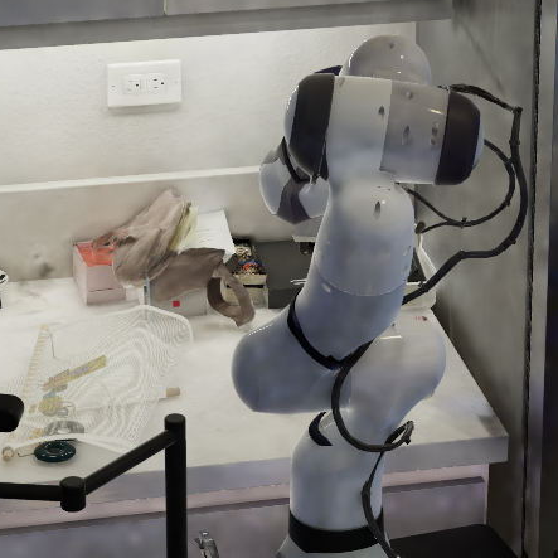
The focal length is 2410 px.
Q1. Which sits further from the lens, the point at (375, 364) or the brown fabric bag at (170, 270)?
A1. The brown fabric bag at (170, 270)

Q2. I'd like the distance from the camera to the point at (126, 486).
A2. 3.18 m

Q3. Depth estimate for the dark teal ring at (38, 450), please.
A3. 3.21 m

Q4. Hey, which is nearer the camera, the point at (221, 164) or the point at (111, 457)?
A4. The point at (111, 457)

